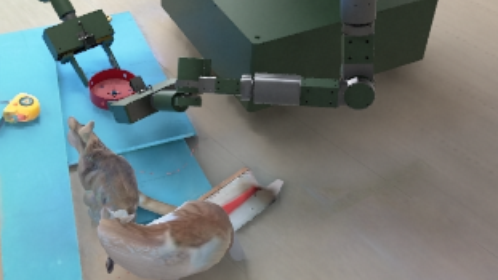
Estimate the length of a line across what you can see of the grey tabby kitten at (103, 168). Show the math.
Real span ≈ 10.1 cm
Endpoints: (78, 175), (127, 163)
Span in the image = √((127 − 78)² + (175 − 163)²) = 50 px
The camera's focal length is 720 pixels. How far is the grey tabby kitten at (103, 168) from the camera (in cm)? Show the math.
Distance = focal length × real span ÷ span in the image = 720 × 10.1 ÷ 50 = 145.4 cm
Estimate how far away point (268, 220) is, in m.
1.456
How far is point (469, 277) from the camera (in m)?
1.367
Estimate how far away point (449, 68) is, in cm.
189.3
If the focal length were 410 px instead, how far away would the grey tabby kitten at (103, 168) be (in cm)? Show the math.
Distance = focal length × real span ÷ span in the image = 410 × 10.1 ÷ 50 = 82.8 cm
